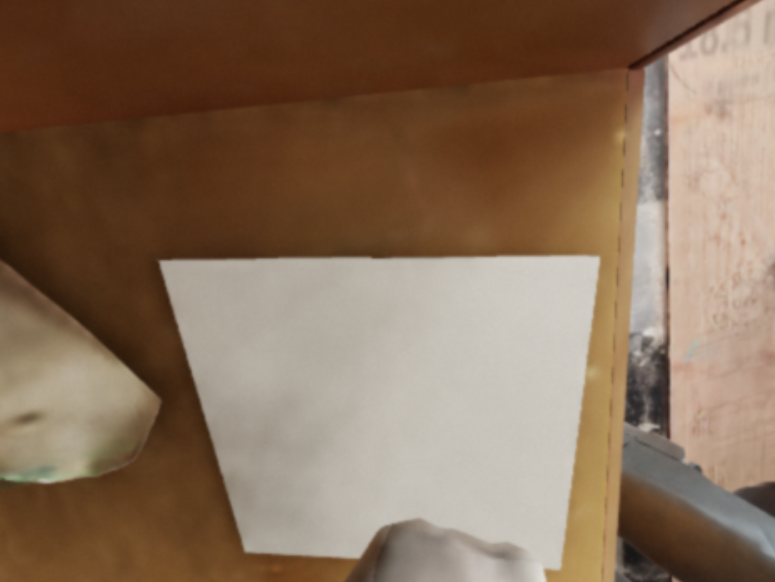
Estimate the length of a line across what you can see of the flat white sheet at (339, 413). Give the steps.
Physical size ≈ 13.6 cm
Opposite edges: (205, 415), (579, 412)
Size in the image = √((579 − 205)² + (415 − 412)²) = 374 px
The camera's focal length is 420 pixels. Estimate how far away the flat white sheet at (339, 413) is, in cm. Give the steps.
Depth = focal length × physical size ÷ size in the image = 420 × 13.6 ÷ 374 = 15.3 cm
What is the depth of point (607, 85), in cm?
12.8
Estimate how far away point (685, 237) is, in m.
0.91
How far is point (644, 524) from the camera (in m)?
0.39
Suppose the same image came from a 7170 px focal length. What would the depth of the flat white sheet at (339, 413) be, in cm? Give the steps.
Depth = focal length × physical size ÷ size in the image = 7170 × 13.6 ÷ 374 = 260.7 cm
